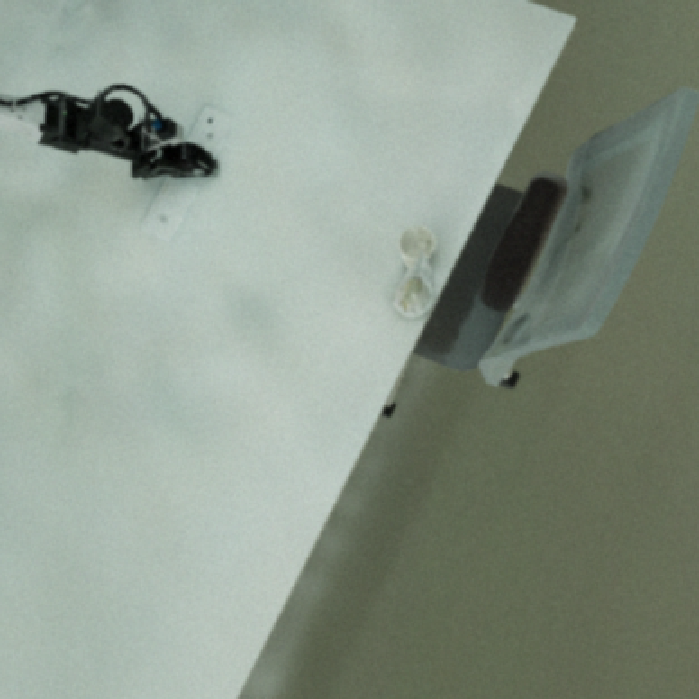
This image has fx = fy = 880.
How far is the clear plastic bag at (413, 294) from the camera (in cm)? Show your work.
Physical span ≈ 9.7 cm
Endpoints: (399, 313), (432, 271)
Span in the image = √((432 - 399)² + (313 - 271)²) = 53 px
Distance from the camera = focal length · physical span / span in the image = 880 · 9.7 / 53 = 161.1 cm
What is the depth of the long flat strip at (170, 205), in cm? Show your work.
Physical span ≈ 13.8 cm
Endpoints: (155, 235), (186, 176)
Span in the image = √((186 - 155)² + (235 - 176)²) = 67 px
Distance from the camera = focal length · physical span / span in the image = 880 · 13.8 / 67 = 181.3 cm
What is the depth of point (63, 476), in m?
1.74
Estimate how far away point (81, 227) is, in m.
1.83
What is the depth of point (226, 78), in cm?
184.2
